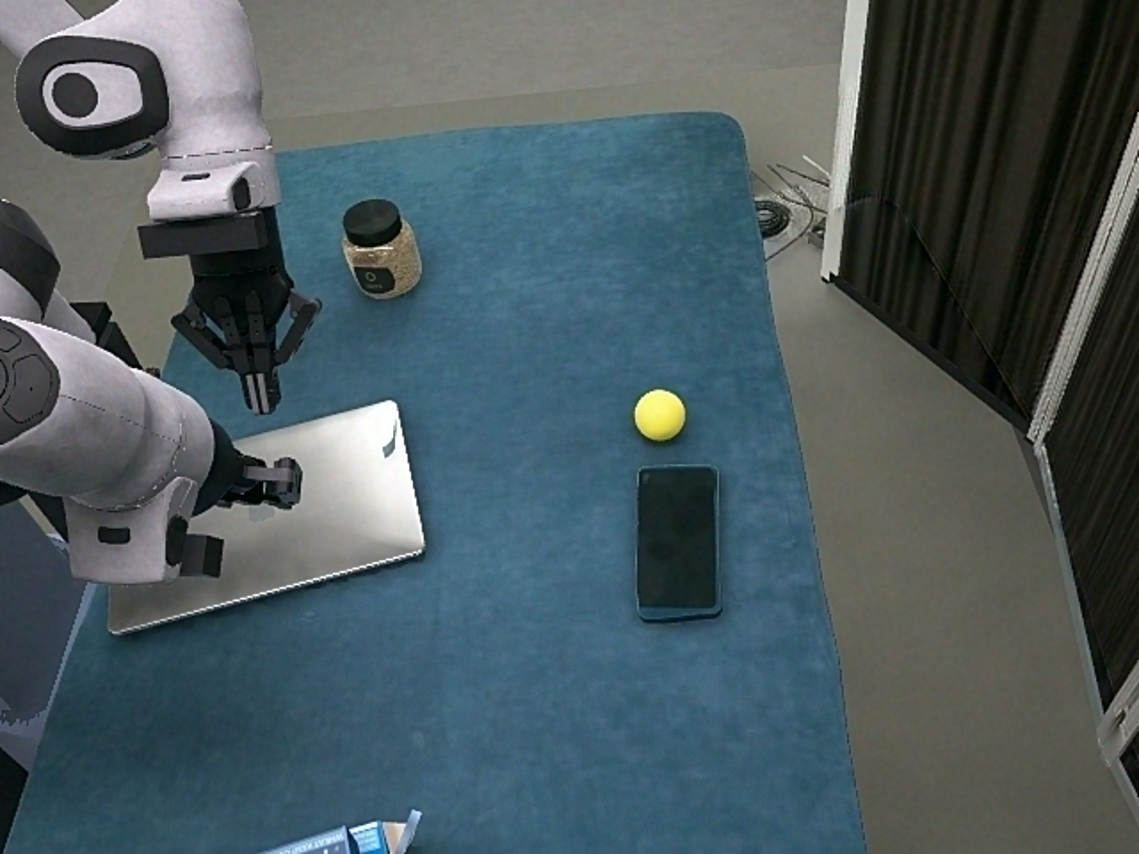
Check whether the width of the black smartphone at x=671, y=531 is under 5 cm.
No

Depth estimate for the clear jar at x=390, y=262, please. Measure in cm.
126.3 cm

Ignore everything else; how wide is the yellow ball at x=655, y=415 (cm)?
5.0 cm

